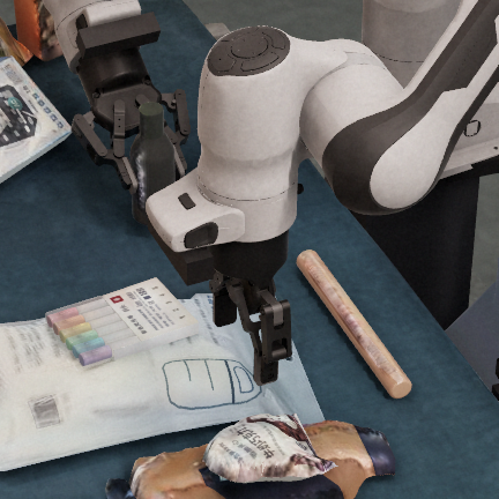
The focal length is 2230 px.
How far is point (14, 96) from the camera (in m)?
2.65
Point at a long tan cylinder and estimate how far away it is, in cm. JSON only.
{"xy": [394, 375], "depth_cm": 228.2}
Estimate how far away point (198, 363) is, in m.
2.30
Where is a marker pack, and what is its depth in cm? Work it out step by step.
Location: (114, 330)
Opposite edges: (62, 342), (181, 304)
Apparent size = √((181 - 62)² + (342 - 304)²) = 125 px
Actual size ≈ 13.8 cm
Depth = focal length × actual size / apparent size = 2230 × 13.8 / 125 = 246.2 cm
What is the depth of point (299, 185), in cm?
198.6
